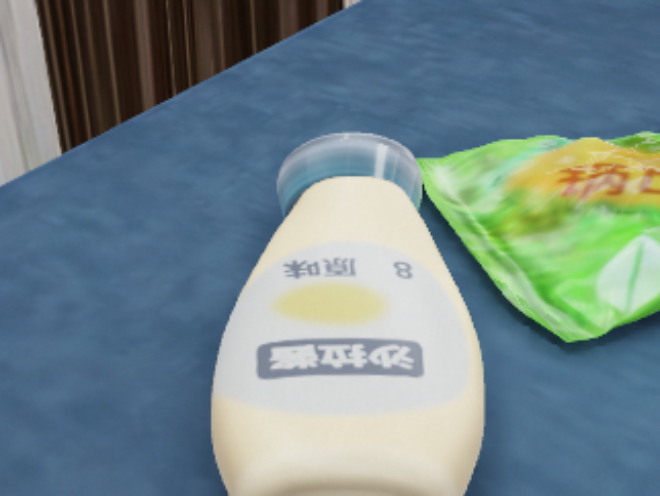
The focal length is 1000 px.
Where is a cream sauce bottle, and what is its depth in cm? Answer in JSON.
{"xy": [376, 478], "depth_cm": 23.5}
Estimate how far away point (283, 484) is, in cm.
23.6
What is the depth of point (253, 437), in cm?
24.4
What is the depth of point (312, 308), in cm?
27.4
